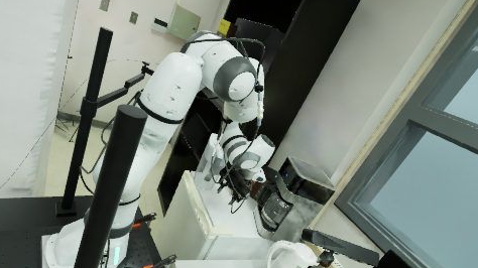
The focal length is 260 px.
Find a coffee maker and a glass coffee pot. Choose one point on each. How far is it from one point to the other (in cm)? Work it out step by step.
Coffee maker: at (311, 187), depth ≈ 109.2 cm
Glass coffee pot: at (276, 202), depth ≈ 120.0 cm
Difference in the image plane ≈ 14.5 cm
Depth difference = 120.0 − 109.2 = 10.8 cm
Straight-line distance = √(difference in the image plane² + depth difference²) = √(14.5² + 10.8²) = 18.1 cm
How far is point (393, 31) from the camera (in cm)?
113.4
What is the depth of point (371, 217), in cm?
119.2
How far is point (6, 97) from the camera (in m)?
0.909
